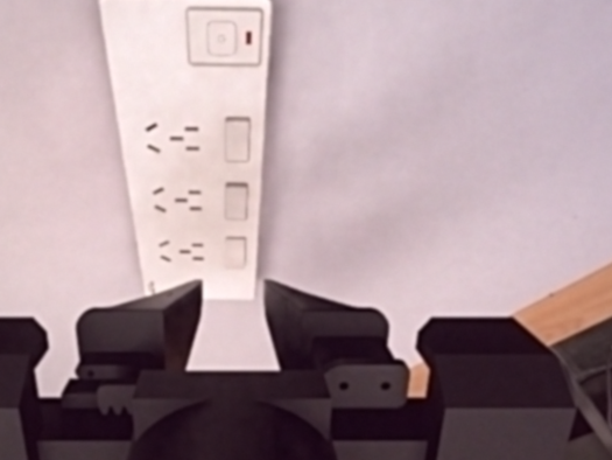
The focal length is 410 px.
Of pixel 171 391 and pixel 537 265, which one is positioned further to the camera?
pixel 537 265

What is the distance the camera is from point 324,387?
10.9 centimetres

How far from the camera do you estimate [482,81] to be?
0.264m

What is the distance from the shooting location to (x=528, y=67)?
0.861 ft

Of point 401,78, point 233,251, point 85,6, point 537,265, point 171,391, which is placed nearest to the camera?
point 171,391

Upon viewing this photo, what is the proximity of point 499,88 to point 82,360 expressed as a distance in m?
0.268

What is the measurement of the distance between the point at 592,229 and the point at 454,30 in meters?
0.202

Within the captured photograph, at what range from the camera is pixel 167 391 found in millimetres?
100

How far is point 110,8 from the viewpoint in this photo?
0.179 metres

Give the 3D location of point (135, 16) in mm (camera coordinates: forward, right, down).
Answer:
(183, -87, -107)

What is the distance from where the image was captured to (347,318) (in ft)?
0.462

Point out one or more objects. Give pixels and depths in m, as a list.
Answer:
- white power strip [217, 113]: 0.222 m

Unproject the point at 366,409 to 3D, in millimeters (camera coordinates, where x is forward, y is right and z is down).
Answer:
(137, 15, 54)

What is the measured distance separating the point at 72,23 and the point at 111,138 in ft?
0.237

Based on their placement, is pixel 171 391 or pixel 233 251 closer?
pixel 171 391

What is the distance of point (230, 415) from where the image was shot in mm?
96

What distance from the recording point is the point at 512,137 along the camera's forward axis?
0.292 m

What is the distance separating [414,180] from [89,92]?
0.740 ft
